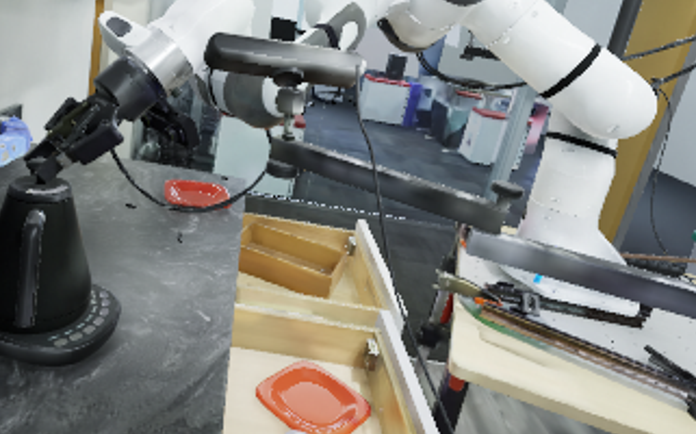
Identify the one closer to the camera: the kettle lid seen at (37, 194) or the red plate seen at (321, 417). The kettle lid.
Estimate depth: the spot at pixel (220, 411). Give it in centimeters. About 63.3 cm.
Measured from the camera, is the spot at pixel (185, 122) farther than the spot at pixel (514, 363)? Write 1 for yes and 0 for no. 0
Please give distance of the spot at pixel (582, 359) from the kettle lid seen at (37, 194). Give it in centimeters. About 80.4 cm.
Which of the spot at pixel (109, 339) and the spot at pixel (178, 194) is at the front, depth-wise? The spot at pixel (109, 339).
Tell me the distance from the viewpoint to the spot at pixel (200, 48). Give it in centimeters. About 65.1 cm.
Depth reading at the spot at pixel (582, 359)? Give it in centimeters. About 91.3 cm.
